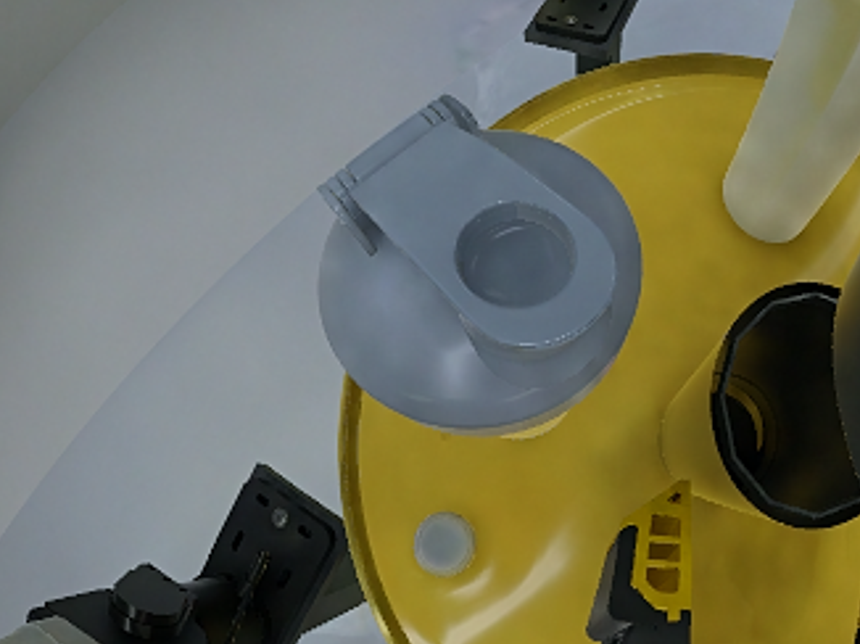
From the image, the width of the grey shaker lid seen at [510, 281] is estimated at 3.0 inches.
